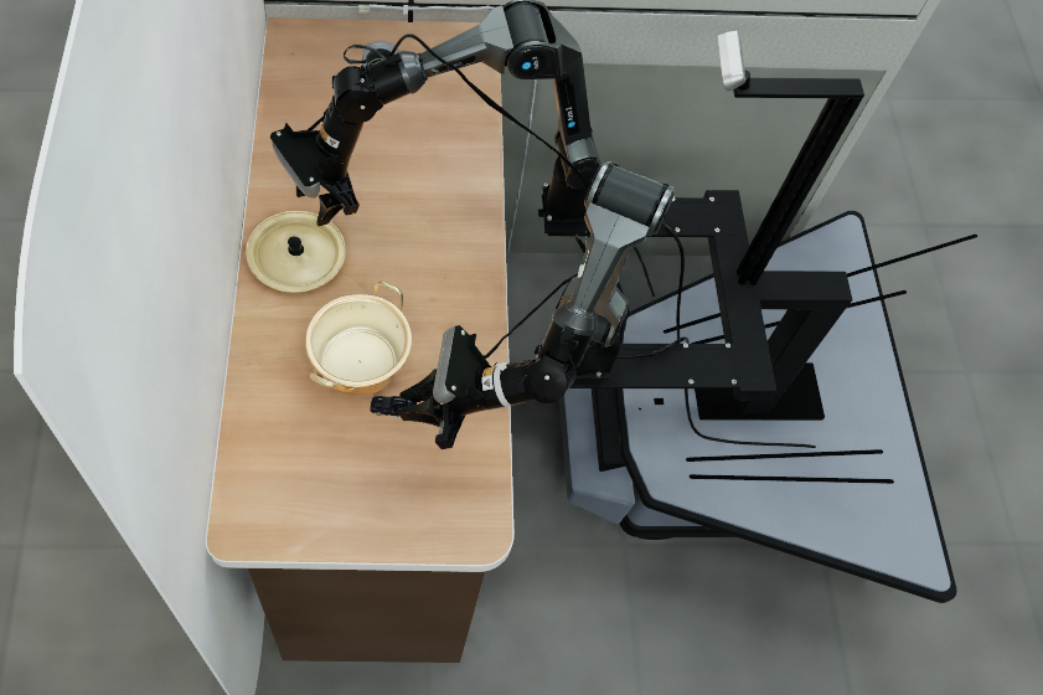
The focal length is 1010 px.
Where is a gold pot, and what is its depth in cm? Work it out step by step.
Position in the image: (354, 354)
Edge pixels: (306, 353), (410, 329)
Apparent size = √((410 − 306)² + (353 − 329)²) = 107 px
Actual size ≈ 16.5 cm
Distance = focal length × actual size / apparent size = 1010 × 16.5 / 107 = 155.7 cm
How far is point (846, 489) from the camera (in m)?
2.038
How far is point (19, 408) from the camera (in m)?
2.403
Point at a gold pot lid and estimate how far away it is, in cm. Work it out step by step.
Position in the image: (278, 262)
Edge pixels: (245, 251), (345, 251)
Apparent size = 345 − 245 = 100 px
Actual size ≈ 16.7 cm
Distance = focal length × actual size / apparent size = 1010 × 16.7 / 100 = 168.7 cm
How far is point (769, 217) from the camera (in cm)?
159.4
